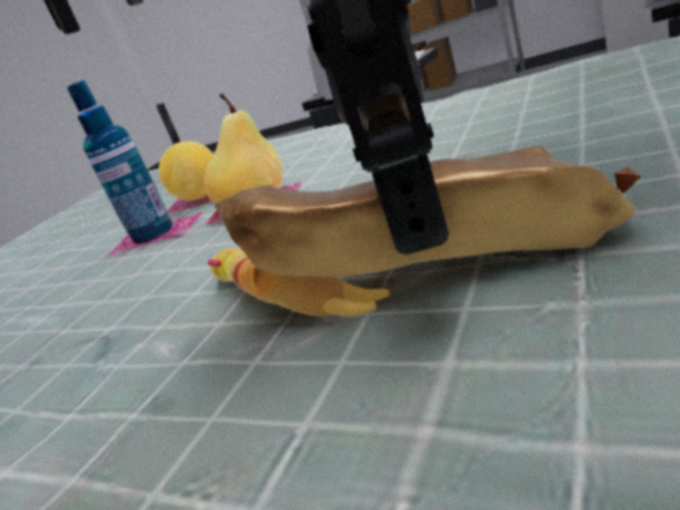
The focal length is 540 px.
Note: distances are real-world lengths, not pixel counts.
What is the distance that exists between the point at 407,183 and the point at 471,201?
0.04 meters

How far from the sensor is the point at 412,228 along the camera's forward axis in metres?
0.21

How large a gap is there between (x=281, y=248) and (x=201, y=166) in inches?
13.17

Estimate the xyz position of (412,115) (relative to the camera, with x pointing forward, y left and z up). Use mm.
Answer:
(177, -23, 45)

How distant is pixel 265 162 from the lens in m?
0.47

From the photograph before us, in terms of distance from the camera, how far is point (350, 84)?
0.572 ft

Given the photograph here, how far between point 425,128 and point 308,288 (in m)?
0.12

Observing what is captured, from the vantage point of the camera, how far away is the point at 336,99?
0.21 meters

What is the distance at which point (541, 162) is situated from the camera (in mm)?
250

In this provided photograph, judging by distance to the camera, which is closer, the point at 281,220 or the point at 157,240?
the point at 281,220

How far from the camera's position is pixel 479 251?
0.26 m

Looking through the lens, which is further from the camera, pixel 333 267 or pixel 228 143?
pixel 228 143

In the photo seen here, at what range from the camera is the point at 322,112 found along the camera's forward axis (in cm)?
89.1

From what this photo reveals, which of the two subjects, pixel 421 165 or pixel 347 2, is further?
pixel 421 165

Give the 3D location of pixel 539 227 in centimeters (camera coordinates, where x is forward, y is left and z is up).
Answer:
(24.8, -8.9, 1.2)

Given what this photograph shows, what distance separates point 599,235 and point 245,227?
6.37 inches

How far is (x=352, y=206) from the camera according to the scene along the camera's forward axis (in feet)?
0.79
